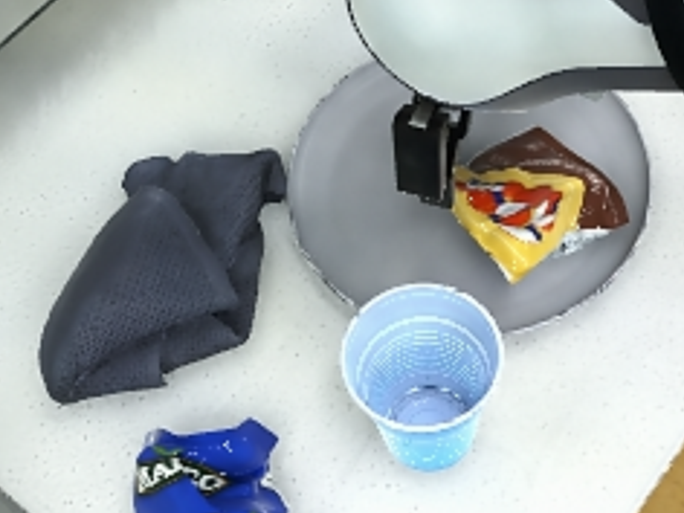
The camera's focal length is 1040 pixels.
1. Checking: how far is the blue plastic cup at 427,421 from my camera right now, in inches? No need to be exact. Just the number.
27
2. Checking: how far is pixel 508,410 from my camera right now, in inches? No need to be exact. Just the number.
27
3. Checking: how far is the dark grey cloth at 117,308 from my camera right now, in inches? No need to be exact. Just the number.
27
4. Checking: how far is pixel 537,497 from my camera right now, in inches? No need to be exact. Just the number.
25
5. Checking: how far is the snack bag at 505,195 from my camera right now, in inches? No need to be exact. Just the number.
28
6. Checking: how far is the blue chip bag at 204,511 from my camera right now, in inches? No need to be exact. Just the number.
23
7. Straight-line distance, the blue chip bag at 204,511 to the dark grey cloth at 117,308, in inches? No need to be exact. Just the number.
6
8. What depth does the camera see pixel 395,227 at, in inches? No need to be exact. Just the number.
30
